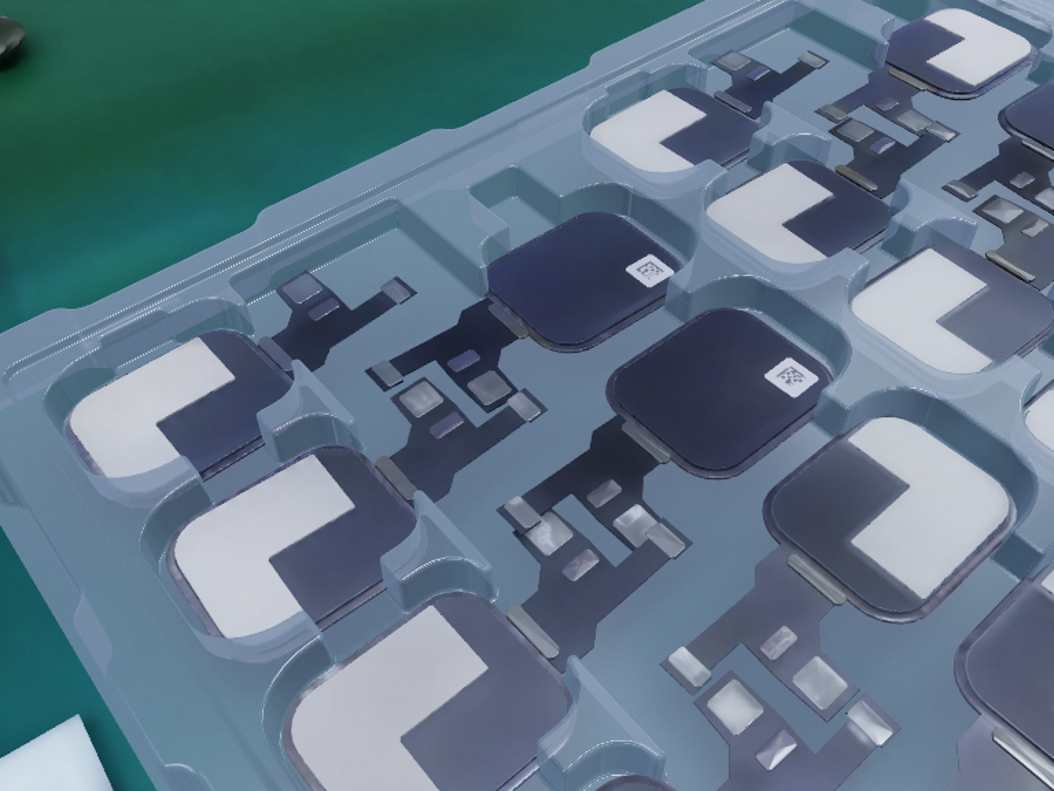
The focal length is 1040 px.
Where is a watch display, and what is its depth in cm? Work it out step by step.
Position in the image: (276, 537)
Endpoints: (194, 612), (540, 402)
Span in pixels = √((540 - 194)² + (612 - 402)²) = 405 px
Real span ≈ 8.2 cm
Depth = focal length · real span / span in pixels = 1040 · 8.2 / 405 = 21.1 cm
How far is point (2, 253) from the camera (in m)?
0.285
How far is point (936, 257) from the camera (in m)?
0.258
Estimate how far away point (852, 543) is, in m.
0.204
